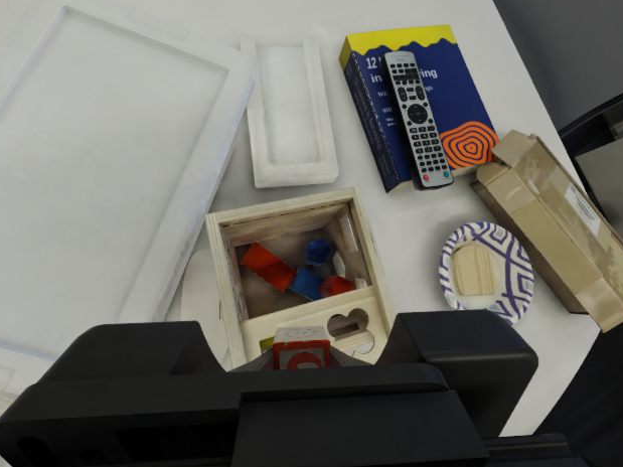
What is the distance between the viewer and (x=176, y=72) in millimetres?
265

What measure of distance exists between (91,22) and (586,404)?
2.014m

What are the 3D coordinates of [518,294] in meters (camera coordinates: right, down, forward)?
(0.299, 0.088, 0.390)

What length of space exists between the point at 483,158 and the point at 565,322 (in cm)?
29.1

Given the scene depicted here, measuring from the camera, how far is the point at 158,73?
0.261 meters

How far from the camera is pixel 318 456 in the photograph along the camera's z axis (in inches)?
1.20

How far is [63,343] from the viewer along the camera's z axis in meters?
0.208

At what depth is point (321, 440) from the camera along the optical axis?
3.2cm

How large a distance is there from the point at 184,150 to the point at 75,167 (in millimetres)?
88

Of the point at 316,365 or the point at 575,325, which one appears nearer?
the point at 316,365

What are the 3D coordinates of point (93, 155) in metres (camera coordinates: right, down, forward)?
(-0.190, -0.068, 0.237)

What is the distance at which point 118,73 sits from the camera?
0.835ft

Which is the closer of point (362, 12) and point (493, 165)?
point (493, 165)

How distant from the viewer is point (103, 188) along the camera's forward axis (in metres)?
0.233

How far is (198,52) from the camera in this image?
26.7 centimetres

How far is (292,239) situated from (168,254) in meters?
0.168

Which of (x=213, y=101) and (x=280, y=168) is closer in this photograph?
(x=213, y=101)
